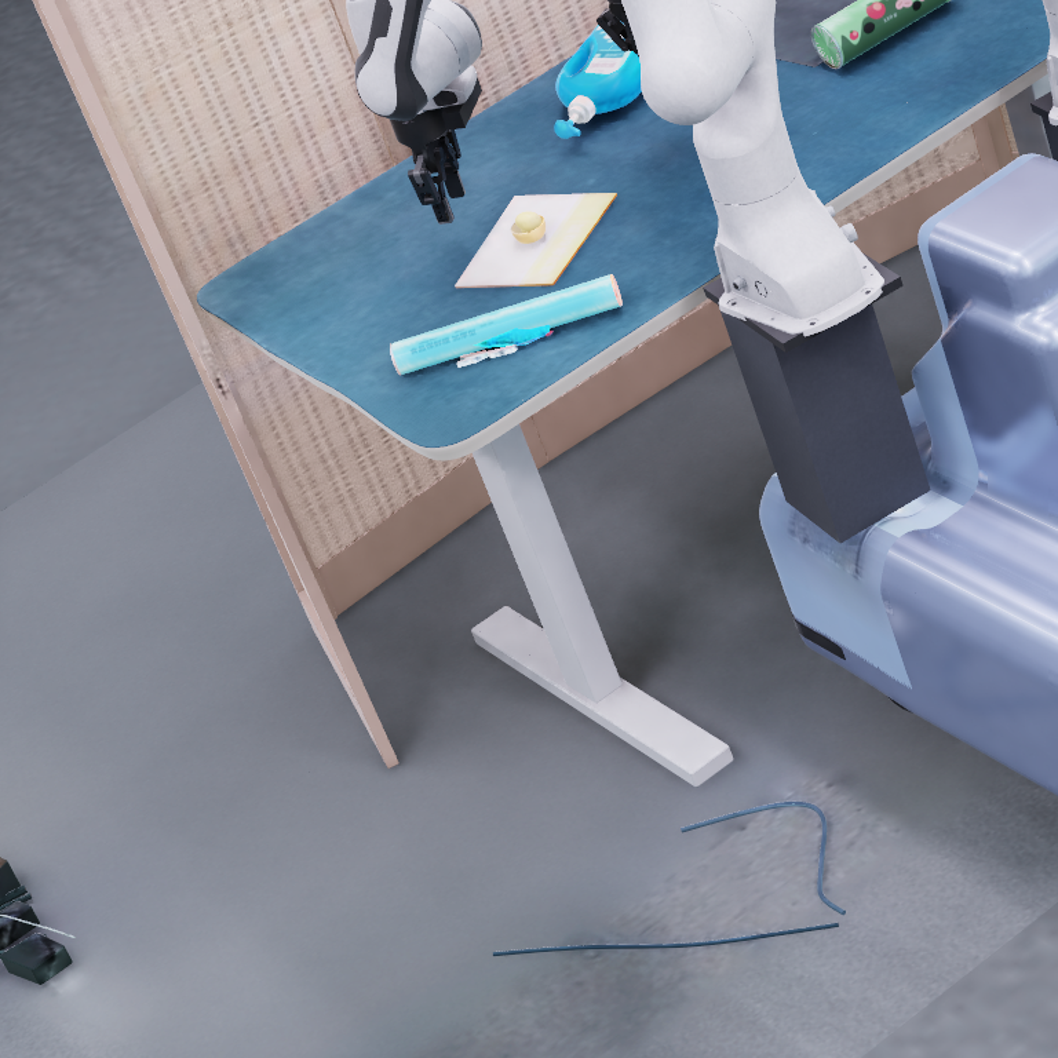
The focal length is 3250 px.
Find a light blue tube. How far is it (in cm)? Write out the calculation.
Location: (484, 335)
Edges: (394, 366), (619, 295)
Span in the image = sqrt((619 - 394)^2 + (366 - 295)^2) = 236 px
Real span ≈ 29.9 cm
Distance = focal length * real span / span in the image = 3250 * 29.9 / 236 = 411.8 cm
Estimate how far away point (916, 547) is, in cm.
407.4
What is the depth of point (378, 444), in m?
5.054
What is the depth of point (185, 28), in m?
4.639
